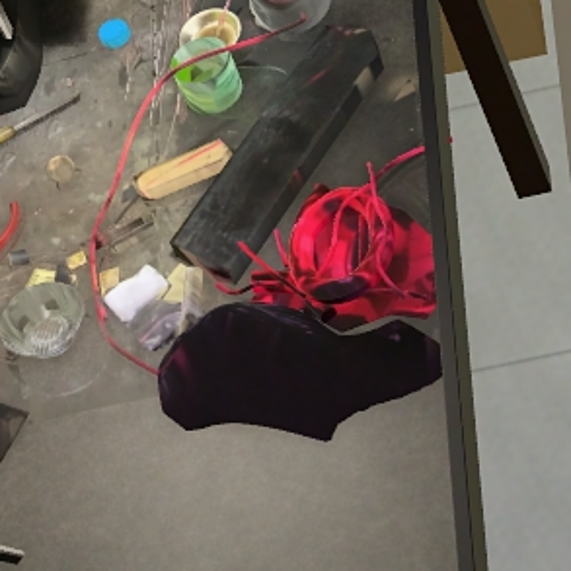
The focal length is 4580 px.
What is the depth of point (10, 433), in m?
4.414
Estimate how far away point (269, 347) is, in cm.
433.8
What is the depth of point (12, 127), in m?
4.656
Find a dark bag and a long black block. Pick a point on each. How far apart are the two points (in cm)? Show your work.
Dark bag: pixel (248, 361), depth ≈ 433.6 cm
Long black block: pixel (203, 236), depth ≈ 446.4 cm
Gap across the image ≈ 12.2 cm
Depth gap = 446.4 − 433.6 = 12.8 cm
Distance = √(gap across the image² + depth gap²) = √(12.2² + 12.8²) = 17.7 cm
